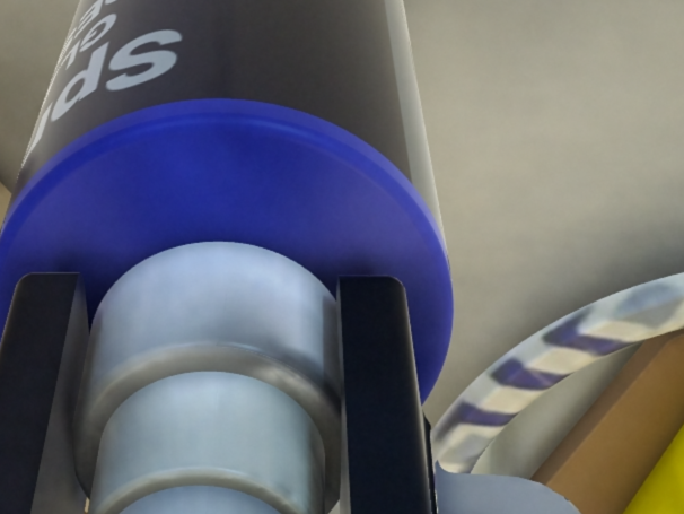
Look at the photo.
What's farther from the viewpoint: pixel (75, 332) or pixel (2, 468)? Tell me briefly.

When pixel (75, 332) and pixel (2, 468) are compared by camera distance, the farther is pixel (75, 332).

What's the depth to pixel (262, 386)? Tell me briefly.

Pixel (262, 386) sits 120 millimeters from the camera.

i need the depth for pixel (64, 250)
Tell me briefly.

Pixel (64, 250) appears at a camera distance of 135 millimeters.

